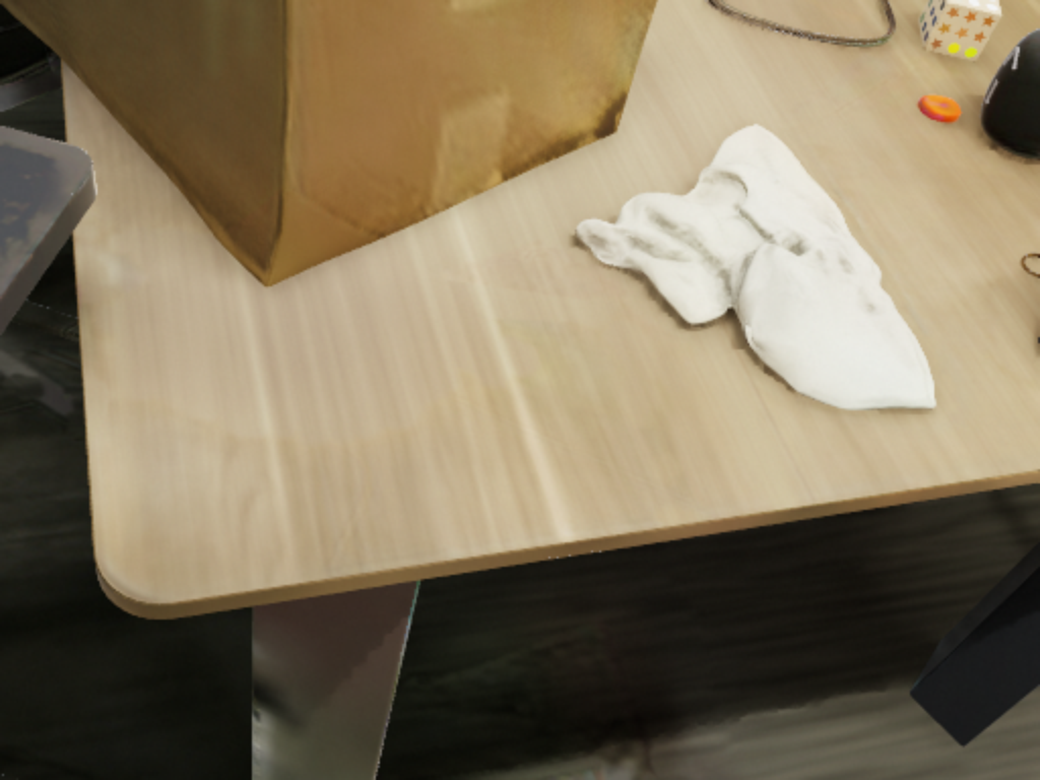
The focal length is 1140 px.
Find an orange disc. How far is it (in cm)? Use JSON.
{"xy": [947, 106], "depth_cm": 111.2}
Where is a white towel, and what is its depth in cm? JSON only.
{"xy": [750, 206], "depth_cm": 91.3}
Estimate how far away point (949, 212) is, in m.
1.017
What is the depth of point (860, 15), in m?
1.211
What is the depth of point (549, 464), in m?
0.758
